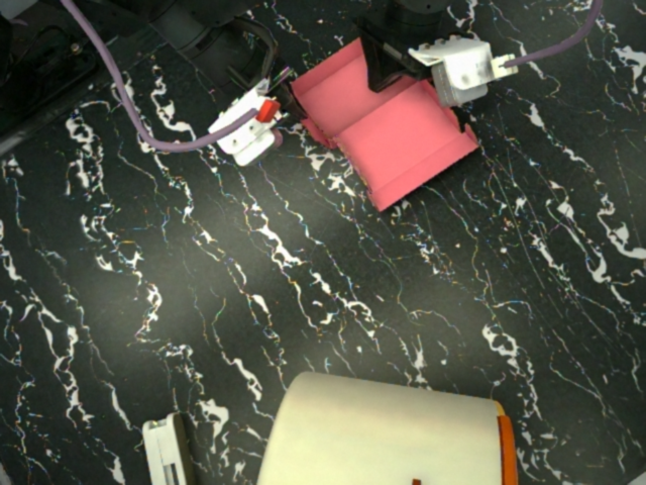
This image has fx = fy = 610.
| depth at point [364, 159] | 66.7 cm |
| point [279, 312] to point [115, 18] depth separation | 19.4 cm |
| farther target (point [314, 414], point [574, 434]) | point [574, 434] |
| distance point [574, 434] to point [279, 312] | 33.3 cm |
